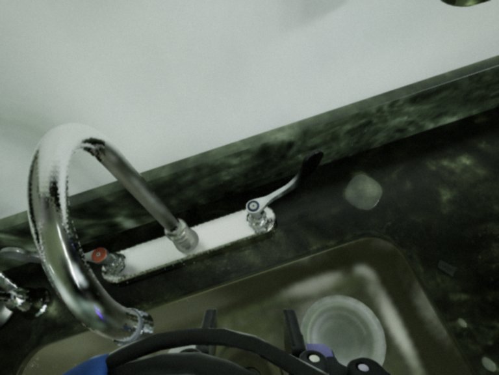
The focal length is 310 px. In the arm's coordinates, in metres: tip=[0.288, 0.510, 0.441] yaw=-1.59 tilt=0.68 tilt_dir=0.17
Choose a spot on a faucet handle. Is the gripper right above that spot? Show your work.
Faucet handle: pixel (266, 200)
Going straight down, the gripper lands at: (283, 350)
Error right in the picture ≈ -0.003 m
Error up in the picture ≈ 0.160 m
Picture right, in the arm's axes = (cos(yaw), sin(yaw)) = (cos(-1.59), sin(-1.59)) = (-0.019, -1.000)
Picture up, in the arm's axes = (-sin(yaw), cos(yaw)) = (1.000, -0.019)
Move = error right × picture right + error up × picture up = -0.003 × (-0.019, -1.000) + 0.160 × (1.000, -0.019) = (0.160, 0.000) m
Goal = tip + move = (0.288, 0.510) + (0.160, 0.000) = (0.448, 0.510) m
Length of the move = √(0.160² + 0.000²) = 0.160 m
Lined up (within 0.02 m)? 0.160 ≥ 0.02, so no
